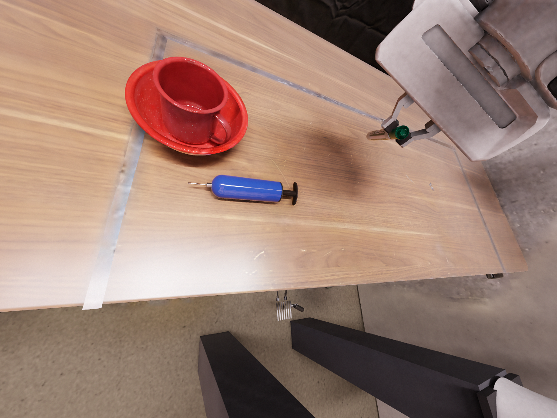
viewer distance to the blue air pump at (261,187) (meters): 0.312
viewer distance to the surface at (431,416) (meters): 0.501
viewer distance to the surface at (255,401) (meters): 0.421
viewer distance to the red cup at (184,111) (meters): 0.256
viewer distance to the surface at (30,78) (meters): 0.258
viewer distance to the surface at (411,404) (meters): 0.543
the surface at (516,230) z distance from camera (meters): 0.778
